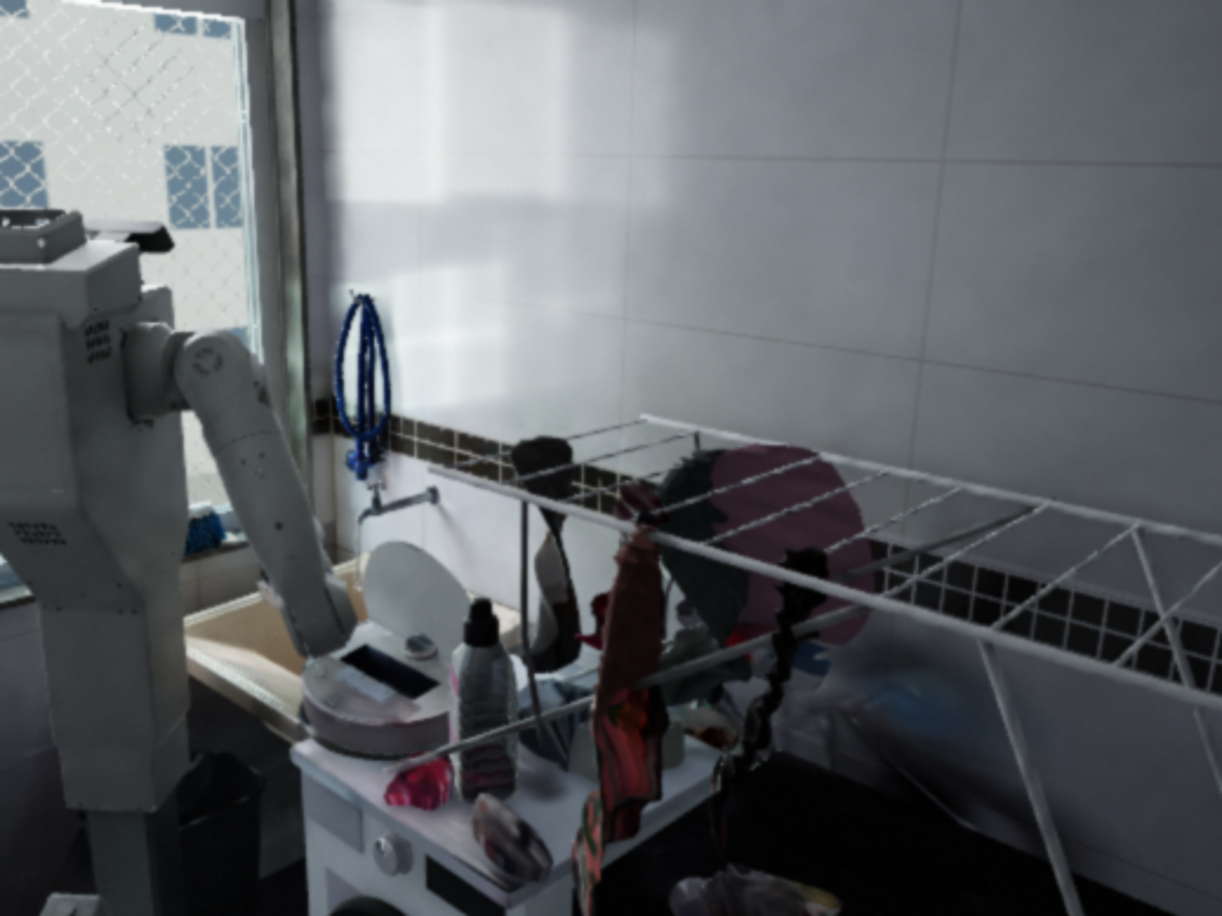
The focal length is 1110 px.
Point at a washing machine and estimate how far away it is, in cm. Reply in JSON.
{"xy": [326, 801], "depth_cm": 191.1}
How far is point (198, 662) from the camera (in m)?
2.249
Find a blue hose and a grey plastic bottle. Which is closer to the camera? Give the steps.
Blue hose: at (368, 354), depth ≈ 259.6 cm
Grey plastic bottle: at (476, 665), depth ≈ 173.8 cm
Compare the depths: 173.8 < 259.6
Answer: grey plastic bottle
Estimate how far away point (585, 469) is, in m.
2.230
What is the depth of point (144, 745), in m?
1.883
